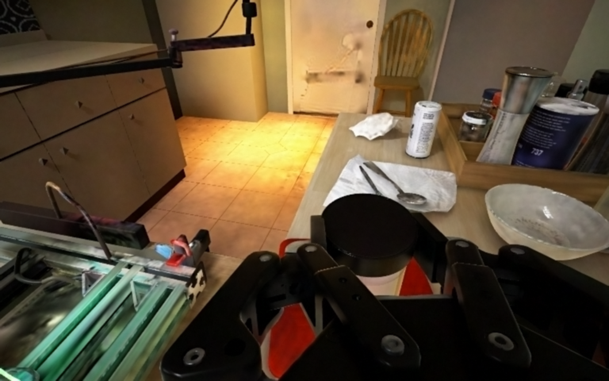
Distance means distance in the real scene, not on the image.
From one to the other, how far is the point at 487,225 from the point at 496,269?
40.1 cm

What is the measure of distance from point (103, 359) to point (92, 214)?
150.7 centimetres

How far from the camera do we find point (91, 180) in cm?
148.9

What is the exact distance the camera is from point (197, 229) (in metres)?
1.818

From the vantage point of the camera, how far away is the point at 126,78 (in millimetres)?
1618

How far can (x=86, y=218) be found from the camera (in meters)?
0.414

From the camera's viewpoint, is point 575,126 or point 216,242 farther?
point 216,242

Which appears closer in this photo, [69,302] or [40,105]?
[69,302]

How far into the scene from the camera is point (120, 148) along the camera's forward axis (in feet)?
5.362

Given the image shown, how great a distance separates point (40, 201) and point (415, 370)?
167.1 centimetres

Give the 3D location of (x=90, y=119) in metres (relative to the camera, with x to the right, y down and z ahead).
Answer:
(-1.065, -0.354, 1.461)

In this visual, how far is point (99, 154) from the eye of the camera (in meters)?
1.514

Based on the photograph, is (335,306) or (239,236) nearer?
(335,306)

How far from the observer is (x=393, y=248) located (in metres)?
0.141

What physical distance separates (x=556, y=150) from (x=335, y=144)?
1.343 feet

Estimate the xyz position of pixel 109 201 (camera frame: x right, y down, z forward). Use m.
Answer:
(-1.070, 0.059, 1.612)

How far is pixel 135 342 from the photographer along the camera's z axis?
32.6 cm
